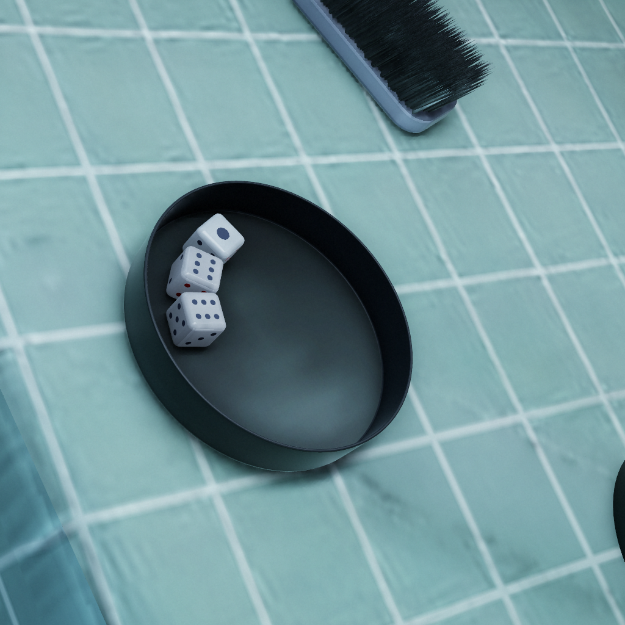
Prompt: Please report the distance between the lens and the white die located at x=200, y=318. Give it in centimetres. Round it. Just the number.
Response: 35

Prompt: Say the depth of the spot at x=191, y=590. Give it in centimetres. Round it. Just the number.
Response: 33

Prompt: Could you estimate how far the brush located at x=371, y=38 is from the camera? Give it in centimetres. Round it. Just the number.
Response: 45

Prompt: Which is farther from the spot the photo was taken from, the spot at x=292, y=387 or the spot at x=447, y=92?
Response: spot at x=447, y=92

